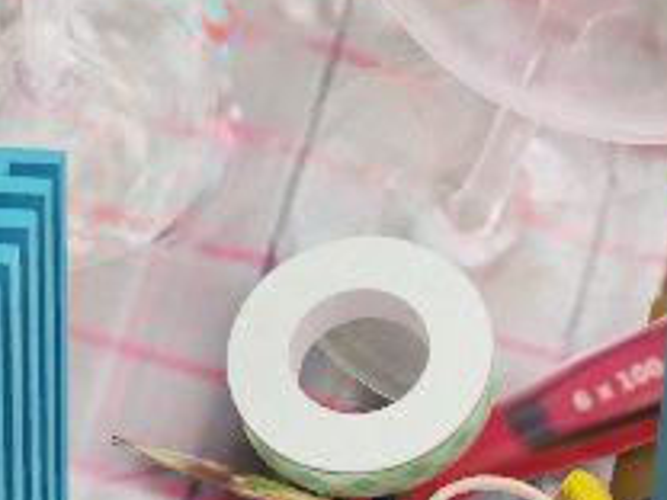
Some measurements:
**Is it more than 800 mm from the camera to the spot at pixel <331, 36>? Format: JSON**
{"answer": false}

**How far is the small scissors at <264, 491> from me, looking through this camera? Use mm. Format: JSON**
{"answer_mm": 384}

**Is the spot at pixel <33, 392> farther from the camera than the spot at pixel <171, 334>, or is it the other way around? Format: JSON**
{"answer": "spot at pixel <171, 334>"}

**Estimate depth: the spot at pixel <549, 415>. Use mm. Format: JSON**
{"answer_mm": 389}

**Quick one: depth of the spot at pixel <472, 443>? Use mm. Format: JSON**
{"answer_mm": 388}

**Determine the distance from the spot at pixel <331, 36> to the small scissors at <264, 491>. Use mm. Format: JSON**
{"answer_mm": 103}

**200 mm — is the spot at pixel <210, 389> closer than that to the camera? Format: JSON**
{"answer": false}

